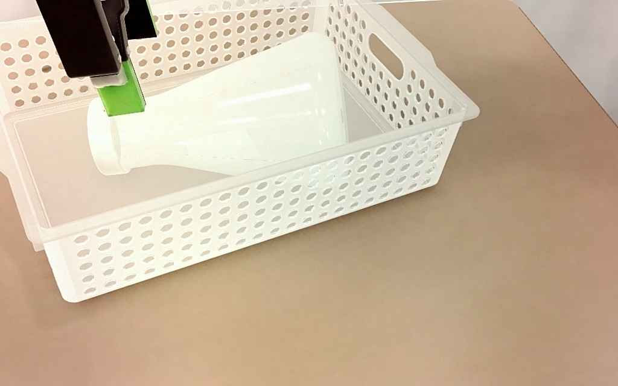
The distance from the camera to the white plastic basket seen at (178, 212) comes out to 16 in.
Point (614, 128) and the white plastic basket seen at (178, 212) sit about 15 in from each other.
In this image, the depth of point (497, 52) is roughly 26 in.
